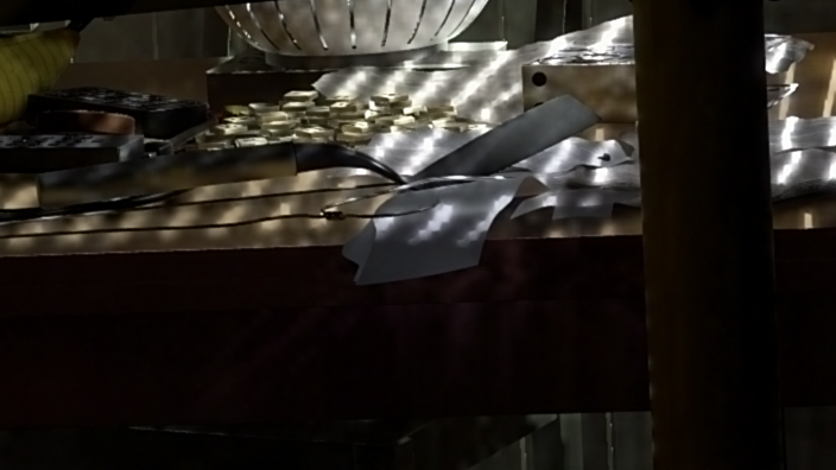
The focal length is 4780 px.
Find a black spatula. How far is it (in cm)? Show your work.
Pixel: (208, 170)
Endpoints: (41, 208), (592, 126)
Apparent size = sqrt((592 - 41)**2 + (208 - 126)**2) = 557 px
True size ~ 33.6 cm
Depth = focal length * true size / apparent size = 4780 * 33.6 / 557 = 288.3 cm
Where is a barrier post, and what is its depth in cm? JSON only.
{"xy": [713, 153], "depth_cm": 224.9}
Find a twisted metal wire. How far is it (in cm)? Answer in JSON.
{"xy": [329, 214], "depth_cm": 274.8}
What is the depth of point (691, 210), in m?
2.254
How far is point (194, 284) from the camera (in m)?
2.731
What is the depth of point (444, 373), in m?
2.729
